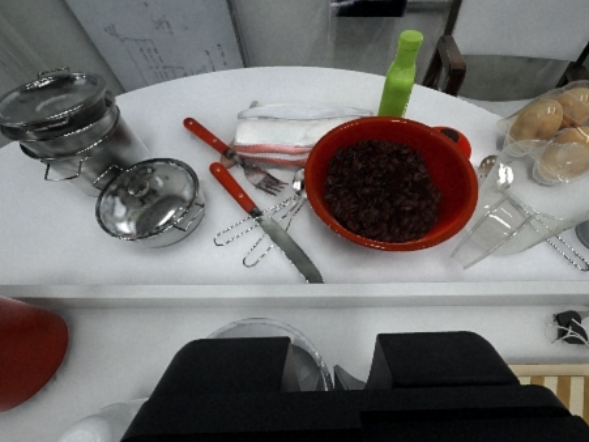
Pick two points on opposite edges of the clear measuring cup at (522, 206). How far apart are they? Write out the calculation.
Physical size ≈ 8.3 cm
Edge pixels: (498, 154), (539, 243)
Size in the image = sqrt((539 - 498)^2 + (243 - 154)^2) = 98 px
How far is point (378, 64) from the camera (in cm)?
107.6
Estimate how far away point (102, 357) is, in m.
0.226
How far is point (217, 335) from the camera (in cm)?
14.2
